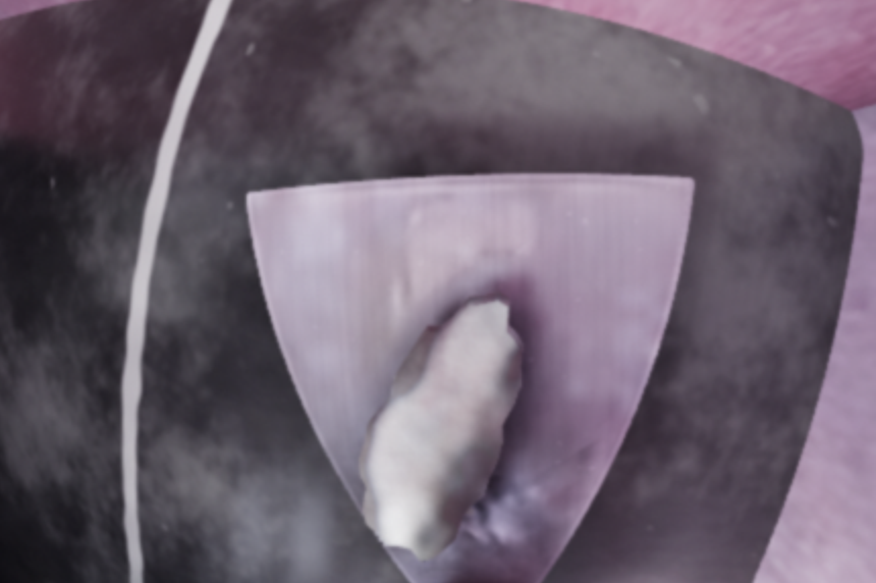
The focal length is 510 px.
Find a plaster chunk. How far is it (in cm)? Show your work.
Pixel: (418, 435)
Edge pixels: (389, 398), (502, 444)
Apparent size = √((502 - 389)² + (444 - 398)²) = 122 px
True size ≈ 2.3 cm
Distance = focal length × true size / apparent size = 510 × 2.3 / 122 = 9.6 cm
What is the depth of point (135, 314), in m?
0.133
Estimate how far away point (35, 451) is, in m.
0.139
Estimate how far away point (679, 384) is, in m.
0.141
